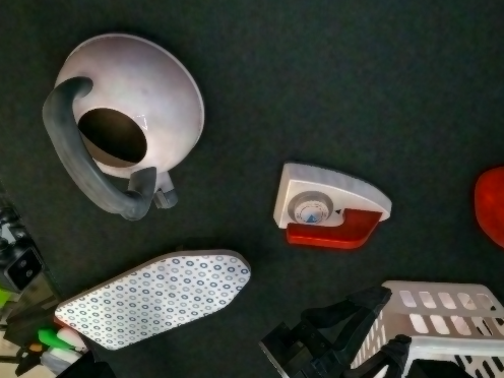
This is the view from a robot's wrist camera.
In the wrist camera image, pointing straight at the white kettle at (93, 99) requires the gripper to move up.
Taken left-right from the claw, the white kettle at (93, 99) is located 12.3 centimeters left.
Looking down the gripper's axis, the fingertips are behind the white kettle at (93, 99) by 19.9 centimeters.
